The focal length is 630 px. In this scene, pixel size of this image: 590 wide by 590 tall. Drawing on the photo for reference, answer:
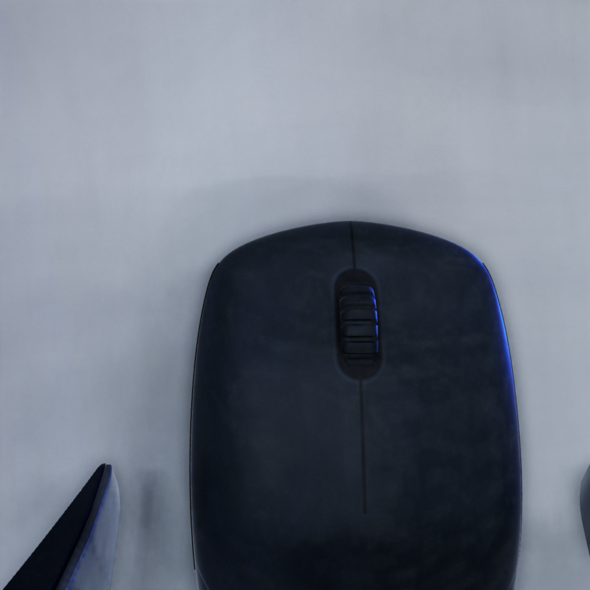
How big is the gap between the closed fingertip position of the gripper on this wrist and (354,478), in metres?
0.016

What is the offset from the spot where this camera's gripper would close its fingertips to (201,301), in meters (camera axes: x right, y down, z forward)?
(-0.031, -0.034, 0.018)

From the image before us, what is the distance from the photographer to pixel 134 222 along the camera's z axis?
139mm

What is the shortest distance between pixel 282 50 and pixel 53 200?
0.061 m

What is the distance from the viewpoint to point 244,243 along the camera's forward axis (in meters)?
0.140

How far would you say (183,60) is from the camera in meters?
0.142

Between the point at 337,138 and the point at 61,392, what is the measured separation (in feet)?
0.269

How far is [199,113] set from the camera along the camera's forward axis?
14.1cm

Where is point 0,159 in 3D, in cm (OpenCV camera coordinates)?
(-6.5, -3.0, 14.0)

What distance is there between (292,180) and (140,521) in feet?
0.265

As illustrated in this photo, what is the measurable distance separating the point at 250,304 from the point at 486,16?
8.7 cm

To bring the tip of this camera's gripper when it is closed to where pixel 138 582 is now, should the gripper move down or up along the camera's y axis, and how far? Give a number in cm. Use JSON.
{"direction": "down", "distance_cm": 2.6}

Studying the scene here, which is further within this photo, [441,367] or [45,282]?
[45,282]

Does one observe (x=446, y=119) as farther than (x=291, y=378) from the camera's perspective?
Yes

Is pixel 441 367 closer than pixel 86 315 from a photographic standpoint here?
Yes

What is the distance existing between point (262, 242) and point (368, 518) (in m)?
0.054

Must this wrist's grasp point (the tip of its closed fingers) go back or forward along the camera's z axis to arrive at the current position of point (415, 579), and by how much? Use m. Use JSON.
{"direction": "back", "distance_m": 0.017}

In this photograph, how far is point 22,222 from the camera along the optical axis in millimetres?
139

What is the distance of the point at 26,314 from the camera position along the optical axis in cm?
13.8

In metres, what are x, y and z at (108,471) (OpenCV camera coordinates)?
(-0.034, 0.032, 0.115)

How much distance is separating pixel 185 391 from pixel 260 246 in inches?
1.48

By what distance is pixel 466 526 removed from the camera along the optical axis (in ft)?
0.351

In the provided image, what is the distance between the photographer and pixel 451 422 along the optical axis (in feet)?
0.362

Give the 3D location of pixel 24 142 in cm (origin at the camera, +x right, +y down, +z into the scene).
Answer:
(-6.0, -3.4, 14.0)

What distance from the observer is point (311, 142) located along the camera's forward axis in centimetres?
14.1
